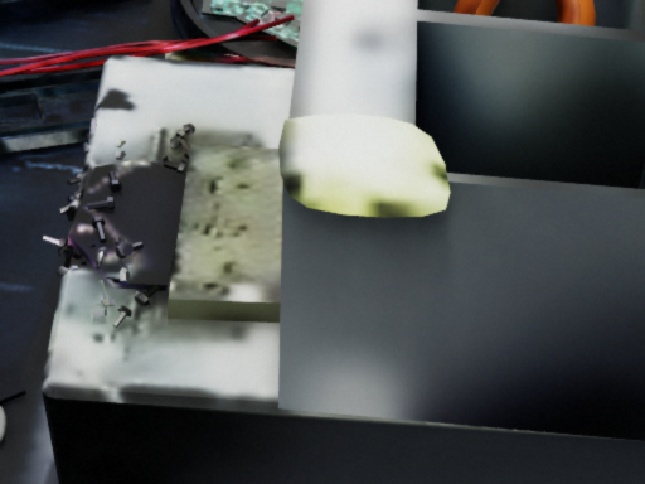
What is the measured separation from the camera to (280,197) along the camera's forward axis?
41.9 centimetres

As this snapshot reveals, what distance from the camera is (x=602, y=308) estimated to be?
1.145 ft

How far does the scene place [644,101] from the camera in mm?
385

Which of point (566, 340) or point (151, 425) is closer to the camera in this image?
point (566, 340)

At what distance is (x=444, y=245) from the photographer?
1.115 ft

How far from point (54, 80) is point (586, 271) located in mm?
306

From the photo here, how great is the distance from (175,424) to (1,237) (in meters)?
0.18

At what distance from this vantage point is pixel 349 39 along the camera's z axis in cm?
36.7

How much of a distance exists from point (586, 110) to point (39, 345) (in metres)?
0.21

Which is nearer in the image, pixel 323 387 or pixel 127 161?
pixel 323 387

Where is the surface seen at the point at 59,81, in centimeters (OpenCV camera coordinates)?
(-10.5, -6.4, 58.9)

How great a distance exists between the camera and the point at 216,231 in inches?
16.04

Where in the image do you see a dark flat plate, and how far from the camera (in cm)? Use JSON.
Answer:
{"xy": [130, 221], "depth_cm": 41.7}

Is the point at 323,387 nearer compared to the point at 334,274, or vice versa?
the point at 334,274

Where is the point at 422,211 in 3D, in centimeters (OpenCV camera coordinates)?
(2.1, -0.7, 31.5)

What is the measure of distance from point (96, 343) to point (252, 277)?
45 mm

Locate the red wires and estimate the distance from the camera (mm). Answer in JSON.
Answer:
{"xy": [156, 52], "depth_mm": 578}

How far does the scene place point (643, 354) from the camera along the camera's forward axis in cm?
35.7

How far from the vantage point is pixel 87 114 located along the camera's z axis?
580 mm
